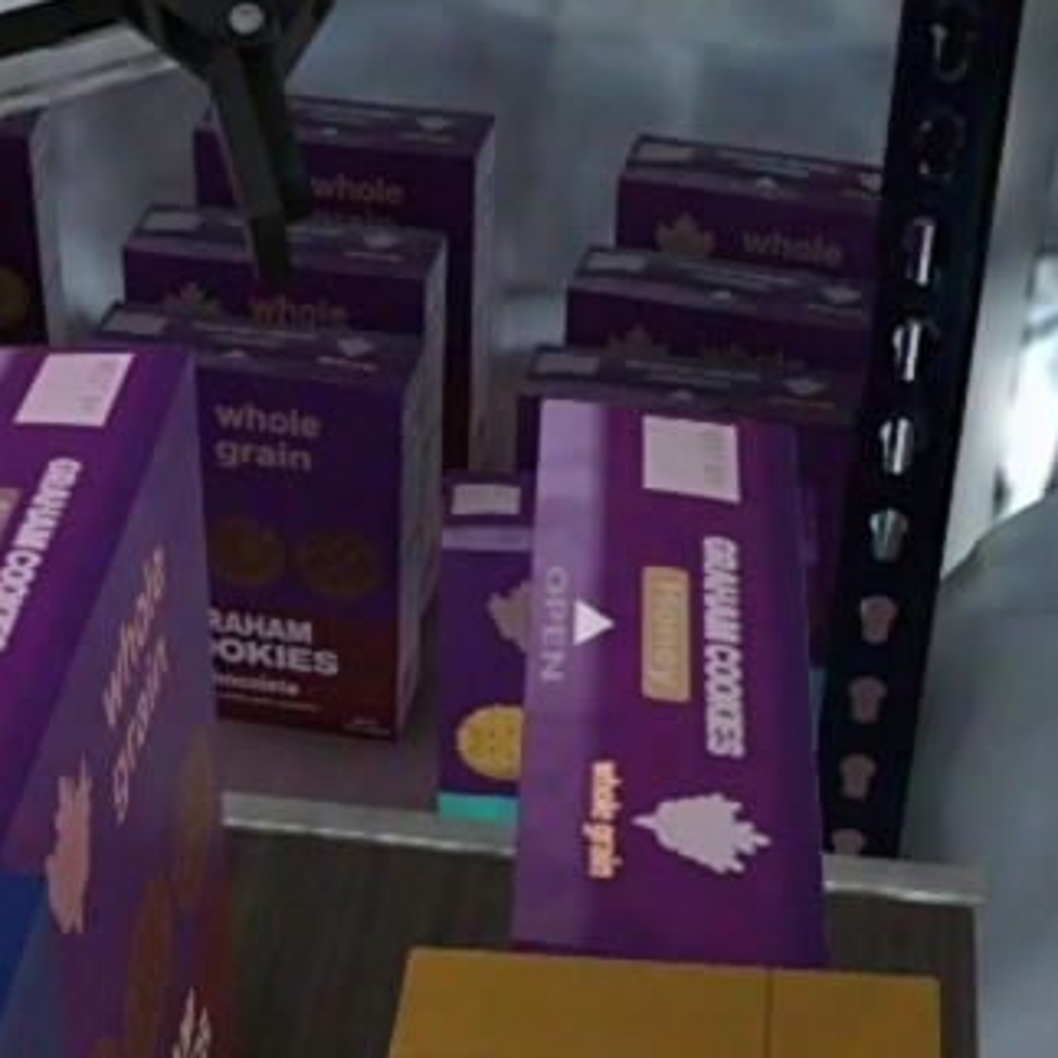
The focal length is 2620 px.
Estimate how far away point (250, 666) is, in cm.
116.8
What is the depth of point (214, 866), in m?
0.551
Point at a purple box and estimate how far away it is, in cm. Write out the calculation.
Position in the image: (699, 610)
Opposite edges: (524, 676), (812, 692)
Apparent size = sqrt((812 - 524)**2 + (692 - 676)**2) = 288 px
Real size ~ 4.6 cm
Distance = focal length * real size / apparent size = 2620 * 4.6 / 288 = 41.8 cm
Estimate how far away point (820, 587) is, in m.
1.065
